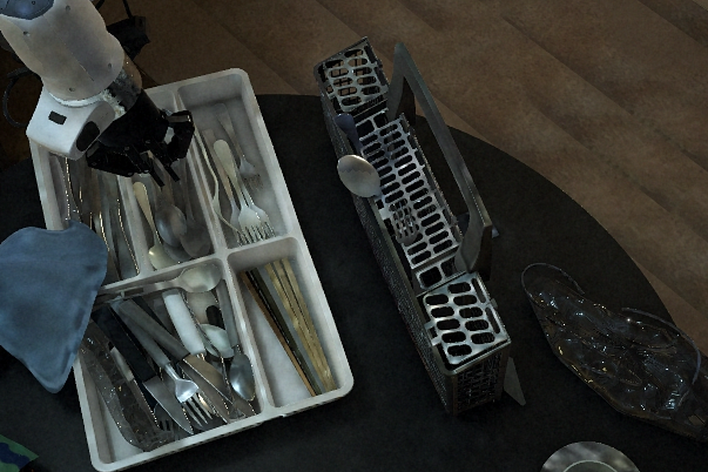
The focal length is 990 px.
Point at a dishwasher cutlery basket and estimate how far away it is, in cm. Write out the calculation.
Pixel: (439, 311)
Opposite edges: (347, 47), (501, 392)
Apparent size = sqrt((501 - 347)**2 + (392 - 47)**2) = 378 px
True size ~ 46.6 cm
Depth = focal length * true size / apparent size = 990 * 46.6 / 378 = 122.0 cm
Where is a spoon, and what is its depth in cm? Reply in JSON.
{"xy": [196, 238], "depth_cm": 124.4}
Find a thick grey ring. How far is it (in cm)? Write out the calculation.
Pixel: (618, 469)
Opposite edges: (541, 469), (638, 469)
Apparent size = 638 - 541 = 97 px
True size ~ 10.5 cm
Depth = focal length * true size / apparent size = 990 * 10.5 / 97 = 107.2 cm
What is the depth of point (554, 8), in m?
2.499
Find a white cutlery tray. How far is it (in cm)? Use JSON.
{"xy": [218, 88], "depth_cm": 135.3}
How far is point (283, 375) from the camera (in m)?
1.157
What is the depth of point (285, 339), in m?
1.176
